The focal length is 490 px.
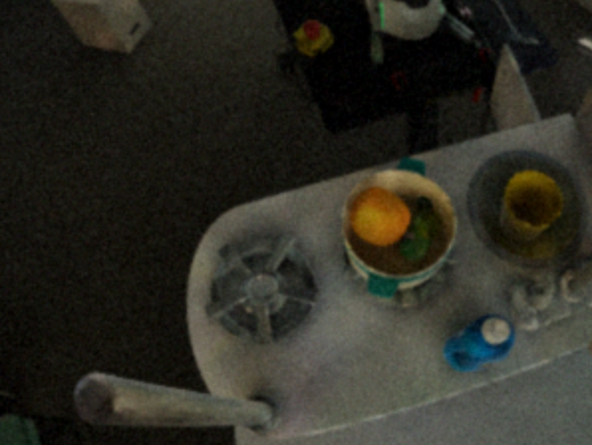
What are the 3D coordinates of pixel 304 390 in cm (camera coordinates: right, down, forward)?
(1.1, 19.1, 53.5)

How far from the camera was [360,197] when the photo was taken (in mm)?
525

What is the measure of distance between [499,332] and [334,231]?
25.7cm

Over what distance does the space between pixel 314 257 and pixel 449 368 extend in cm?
21.0

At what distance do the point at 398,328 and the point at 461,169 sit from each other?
0.731 feet

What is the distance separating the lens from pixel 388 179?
1.791 feet

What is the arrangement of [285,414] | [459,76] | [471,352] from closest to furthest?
[471,352], [285,414], [459,76]

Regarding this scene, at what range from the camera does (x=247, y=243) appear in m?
0.61

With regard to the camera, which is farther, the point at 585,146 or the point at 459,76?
the point at 459,76

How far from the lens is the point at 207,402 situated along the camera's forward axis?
1.084 feet

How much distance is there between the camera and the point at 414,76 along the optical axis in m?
1.04

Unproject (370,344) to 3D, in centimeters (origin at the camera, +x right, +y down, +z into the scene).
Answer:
(8.5, 13.9, 54.4)

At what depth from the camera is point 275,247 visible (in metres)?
0.58

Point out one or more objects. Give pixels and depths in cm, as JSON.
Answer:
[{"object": "yellow cup", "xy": [523, 199], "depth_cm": 62.1}, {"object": "stop button", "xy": [312, 40], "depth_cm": 106.9}]

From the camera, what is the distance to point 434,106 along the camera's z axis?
125.7cm

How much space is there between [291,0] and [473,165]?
829 millimetres

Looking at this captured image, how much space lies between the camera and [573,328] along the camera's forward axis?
506 millimetres

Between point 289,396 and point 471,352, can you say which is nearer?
point 471,352
